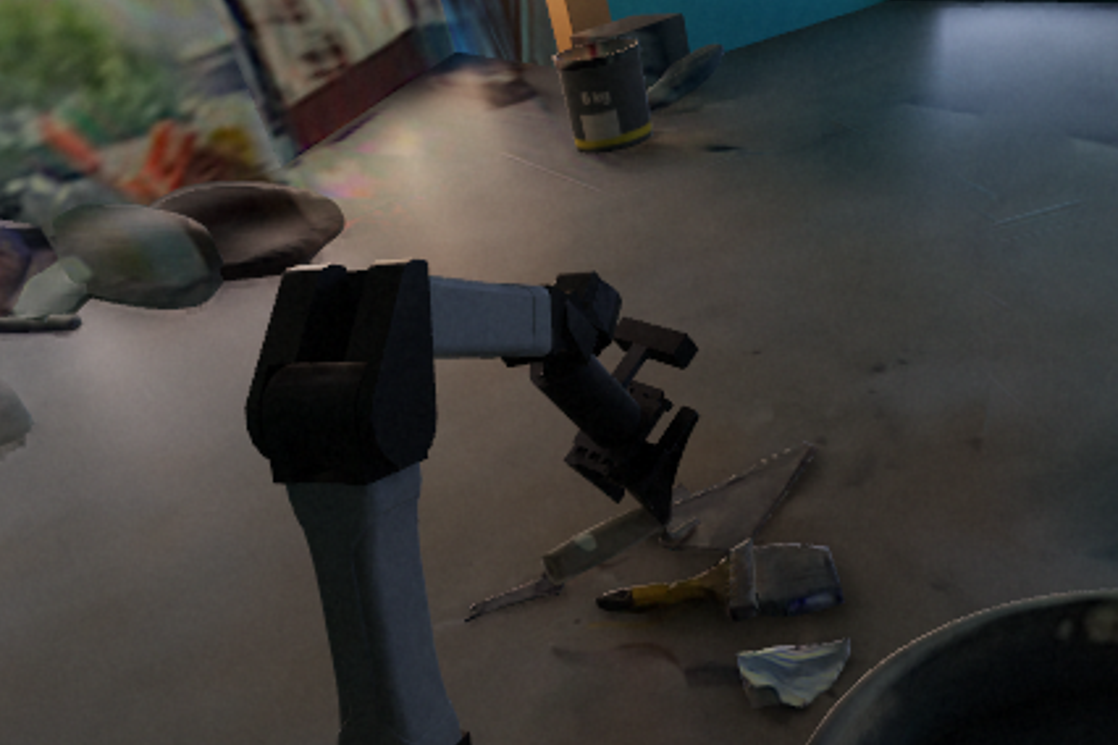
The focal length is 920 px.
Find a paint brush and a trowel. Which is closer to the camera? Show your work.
Paint brush: pixel (809, 570), depth ≈ 88.8 cm
Trowel: pixel (754, 504), depth ≈ 101.0 cm
Depths: 88.8 < 101.0
Closer to the camera: paint brush
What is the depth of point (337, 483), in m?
0.536
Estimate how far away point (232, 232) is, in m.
2.341
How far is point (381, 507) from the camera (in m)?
0.543
